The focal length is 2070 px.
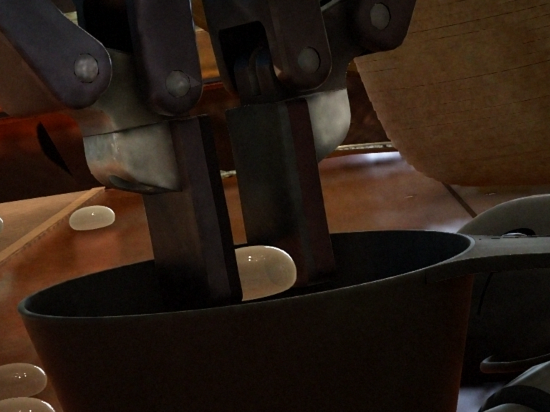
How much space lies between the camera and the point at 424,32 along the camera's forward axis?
2.455ft

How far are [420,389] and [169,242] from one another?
5.9 cm

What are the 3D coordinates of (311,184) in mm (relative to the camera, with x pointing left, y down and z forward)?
(-7, -4, 412)

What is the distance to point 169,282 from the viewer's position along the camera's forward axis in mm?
414

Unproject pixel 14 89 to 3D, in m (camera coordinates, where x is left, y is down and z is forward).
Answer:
(0.049, -0.022, 0.393)

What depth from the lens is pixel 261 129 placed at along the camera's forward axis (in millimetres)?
416

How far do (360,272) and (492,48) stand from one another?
1.002 ft

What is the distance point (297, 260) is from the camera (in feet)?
1.358

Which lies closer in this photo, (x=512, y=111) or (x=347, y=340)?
(x=347, y=340)

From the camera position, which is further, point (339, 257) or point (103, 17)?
point (339, 257)

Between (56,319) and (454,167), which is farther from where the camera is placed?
(454,167)

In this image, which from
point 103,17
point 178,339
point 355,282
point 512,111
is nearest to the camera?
point 178,339

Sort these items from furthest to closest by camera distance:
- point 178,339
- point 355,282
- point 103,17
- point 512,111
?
1. point 512,111
2. point 355,282
3. point 103,17
4. point 178,339

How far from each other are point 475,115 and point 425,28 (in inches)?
1.43

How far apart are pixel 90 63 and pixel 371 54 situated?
0.398 meters

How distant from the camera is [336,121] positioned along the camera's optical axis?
16.52 inches

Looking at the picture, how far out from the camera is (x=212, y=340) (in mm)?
378

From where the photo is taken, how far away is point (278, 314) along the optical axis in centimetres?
37.5

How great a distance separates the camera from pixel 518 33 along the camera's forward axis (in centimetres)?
73.2

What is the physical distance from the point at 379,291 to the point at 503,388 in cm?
9.7

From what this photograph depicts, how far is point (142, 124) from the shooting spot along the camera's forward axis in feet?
1.303

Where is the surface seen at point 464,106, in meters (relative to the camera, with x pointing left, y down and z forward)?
(-0.069, -0.036, 0.752)

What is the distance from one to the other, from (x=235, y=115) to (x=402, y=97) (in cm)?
35.2
